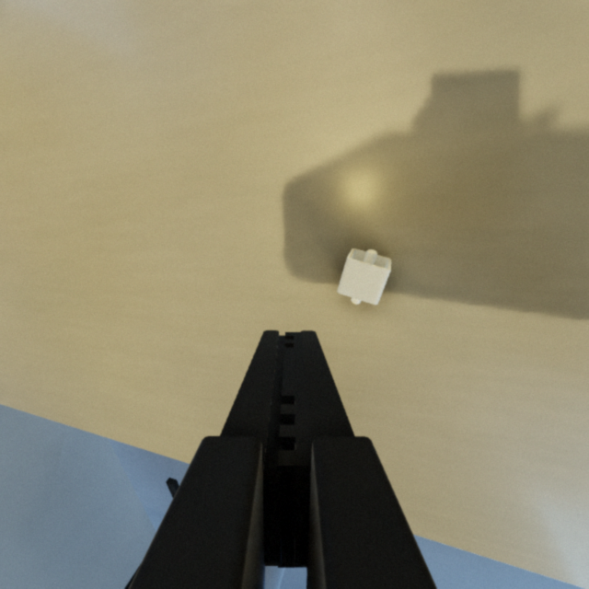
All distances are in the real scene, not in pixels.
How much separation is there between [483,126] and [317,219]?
0.225 feet

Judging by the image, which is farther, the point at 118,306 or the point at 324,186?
the point at 118,306

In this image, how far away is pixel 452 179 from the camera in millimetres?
103

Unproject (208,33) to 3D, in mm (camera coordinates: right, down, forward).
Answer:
(-36, -109, 111)

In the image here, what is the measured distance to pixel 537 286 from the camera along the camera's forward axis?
0.352ft

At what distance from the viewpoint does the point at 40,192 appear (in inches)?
7.07

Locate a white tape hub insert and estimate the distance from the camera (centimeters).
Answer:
(361, 282), 11.1 centimeters

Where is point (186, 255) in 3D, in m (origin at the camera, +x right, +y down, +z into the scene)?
(-0.065, -0.024, 0.159)

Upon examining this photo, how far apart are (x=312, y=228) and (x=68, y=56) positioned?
0.15 m

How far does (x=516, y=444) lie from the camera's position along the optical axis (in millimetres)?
137

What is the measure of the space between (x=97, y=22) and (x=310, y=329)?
0.593 feet

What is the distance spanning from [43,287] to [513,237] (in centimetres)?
31.8

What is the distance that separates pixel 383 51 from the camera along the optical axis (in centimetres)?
9.5

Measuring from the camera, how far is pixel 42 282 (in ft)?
0.72

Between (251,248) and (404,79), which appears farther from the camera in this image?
(251,248)

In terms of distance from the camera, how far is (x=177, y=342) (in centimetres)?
19.3

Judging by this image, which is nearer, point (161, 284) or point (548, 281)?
point (548, 281)

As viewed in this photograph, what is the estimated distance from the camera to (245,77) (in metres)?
0.11
